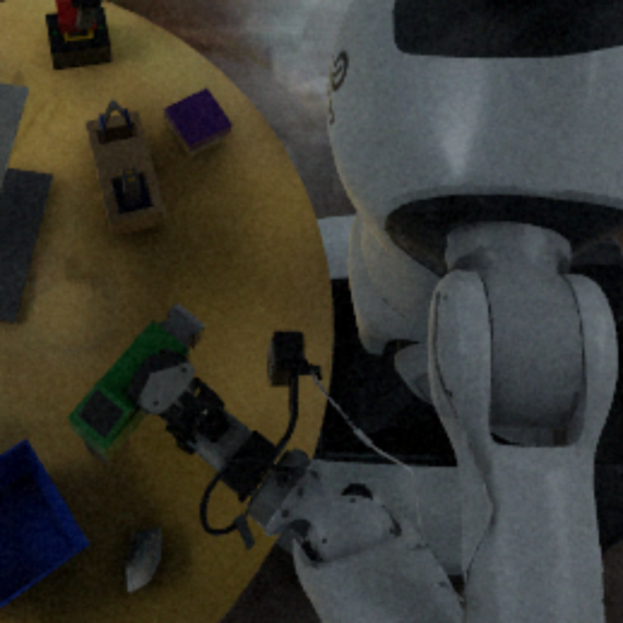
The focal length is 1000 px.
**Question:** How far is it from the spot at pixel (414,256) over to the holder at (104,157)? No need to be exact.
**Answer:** Approximately 0.5 m

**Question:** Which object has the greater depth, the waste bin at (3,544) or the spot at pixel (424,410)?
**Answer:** The spot at pixel (424,410)

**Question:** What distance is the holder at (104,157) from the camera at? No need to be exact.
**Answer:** Approximately 1.3 m

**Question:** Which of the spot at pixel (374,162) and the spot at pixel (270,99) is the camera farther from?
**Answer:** The spot at pixel (270,99)

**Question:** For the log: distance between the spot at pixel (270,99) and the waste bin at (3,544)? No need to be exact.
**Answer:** Approximately 1.3 m

